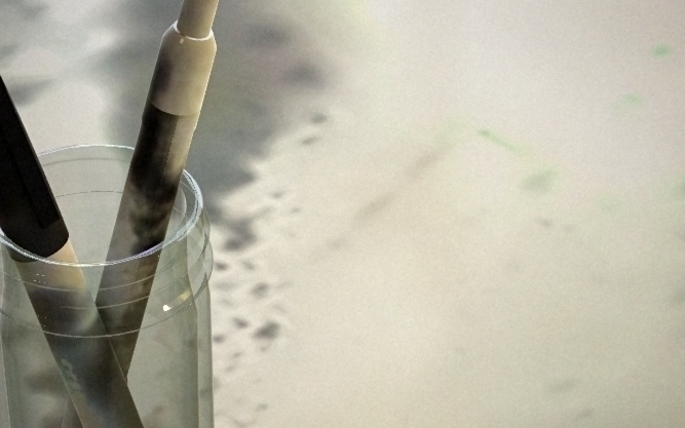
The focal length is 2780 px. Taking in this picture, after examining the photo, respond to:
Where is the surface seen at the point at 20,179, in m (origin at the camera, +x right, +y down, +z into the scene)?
(-0.060, -0.007, 0.521)

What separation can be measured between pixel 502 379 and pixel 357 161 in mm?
94

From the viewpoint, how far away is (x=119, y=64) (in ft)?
2.483

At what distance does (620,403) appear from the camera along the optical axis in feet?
2.095

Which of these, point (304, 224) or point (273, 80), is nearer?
point (304, 224)

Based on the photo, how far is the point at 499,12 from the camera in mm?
773

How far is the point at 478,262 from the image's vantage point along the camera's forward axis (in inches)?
26.90

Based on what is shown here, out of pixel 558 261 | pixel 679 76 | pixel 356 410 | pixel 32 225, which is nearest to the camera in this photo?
pixel 32 225

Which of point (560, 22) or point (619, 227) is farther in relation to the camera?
point (560, 22)

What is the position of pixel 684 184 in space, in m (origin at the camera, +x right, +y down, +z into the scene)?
(0.087, -0.008, 0.707)

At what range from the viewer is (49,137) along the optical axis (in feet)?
2.396

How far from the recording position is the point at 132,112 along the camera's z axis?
0.738 m

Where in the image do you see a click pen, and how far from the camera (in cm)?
[167,101], 52.3 cm

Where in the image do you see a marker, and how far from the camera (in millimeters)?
[39, 216], 524 millimeters

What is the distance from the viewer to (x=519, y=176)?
0.712m

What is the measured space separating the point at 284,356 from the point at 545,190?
9.1 centimetres

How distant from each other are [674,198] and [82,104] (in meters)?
0.160

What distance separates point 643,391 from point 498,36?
154 millimetres

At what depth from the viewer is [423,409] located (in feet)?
2.098
